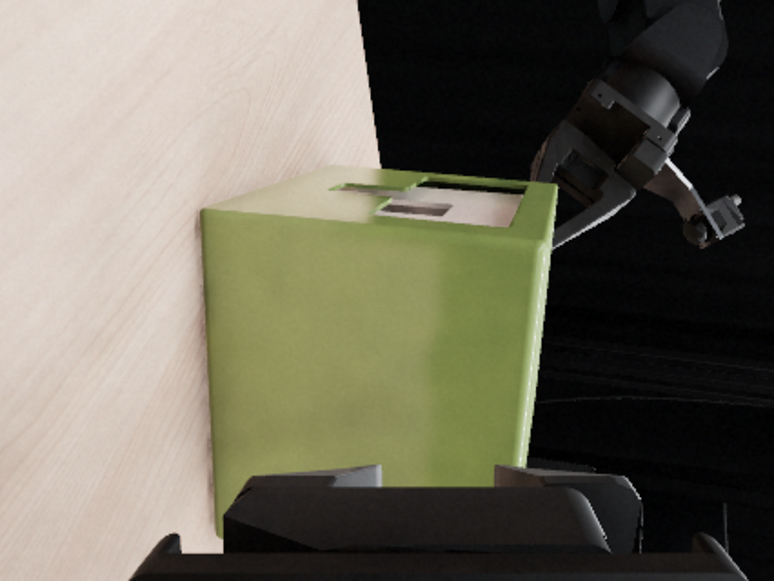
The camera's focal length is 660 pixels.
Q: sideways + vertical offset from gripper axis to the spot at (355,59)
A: Left by 0.05 m, up by 0.17 m.
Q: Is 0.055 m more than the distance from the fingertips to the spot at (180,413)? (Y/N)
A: N.
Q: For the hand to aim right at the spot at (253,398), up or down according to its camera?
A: Up.
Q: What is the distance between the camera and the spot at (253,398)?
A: Approx. 0.26 m.
